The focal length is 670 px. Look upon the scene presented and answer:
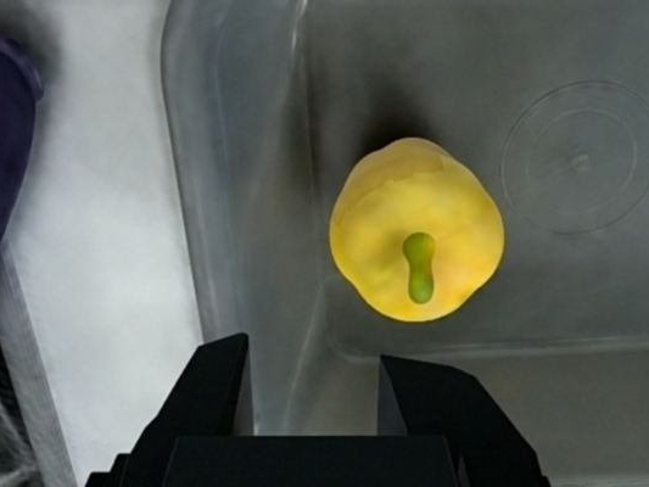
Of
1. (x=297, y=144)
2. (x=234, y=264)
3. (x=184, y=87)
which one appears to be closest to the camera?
(x=184, y=87)

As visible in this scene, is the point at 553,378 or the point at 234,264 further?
the point at 553,378

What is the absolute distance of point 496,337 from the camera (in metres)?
0.264

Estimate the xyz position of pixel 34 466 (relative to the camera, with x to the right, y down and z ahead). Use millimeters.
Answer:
(-89, 69, 206)

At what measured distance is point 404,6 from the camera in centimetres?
21.5

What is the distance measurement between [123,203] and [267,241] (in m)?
0.044

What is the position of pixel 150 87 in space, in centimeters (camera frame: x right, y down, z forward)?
(-4.3, -3.8, 16.3)

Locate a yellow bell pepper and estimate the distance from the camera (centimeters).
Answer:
(427, 230), 18.9 centimeters

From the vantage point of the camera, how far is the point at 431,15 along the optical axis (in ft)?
0.708

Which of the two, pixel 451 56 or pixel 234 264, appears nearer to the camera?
pixel 234 264

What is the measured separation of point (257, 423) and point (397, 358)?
80mm

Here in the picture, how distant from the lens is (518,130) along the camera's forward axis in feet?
0.758

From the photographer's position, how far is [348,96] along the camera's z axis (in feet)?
0.743

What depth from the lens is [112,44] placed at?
0.159 metres

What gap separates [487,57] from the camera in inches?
8.71

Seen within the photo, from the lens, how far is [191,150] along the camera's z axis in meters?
0.164

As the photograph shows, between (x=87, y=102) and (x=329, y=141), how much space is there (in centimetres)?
9.1

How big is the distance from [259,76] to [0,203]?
7.5cm
